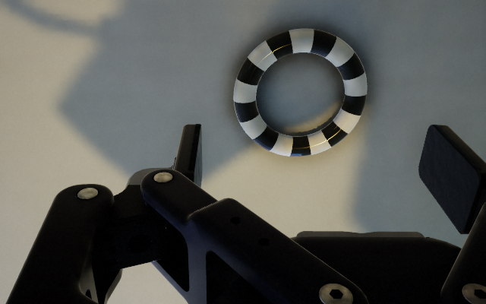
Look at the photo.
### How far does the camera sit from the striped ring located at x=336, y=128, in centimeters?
Approximately 20.7cm.

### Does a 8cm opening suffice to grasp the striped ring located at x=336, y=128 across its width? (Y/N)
Y.

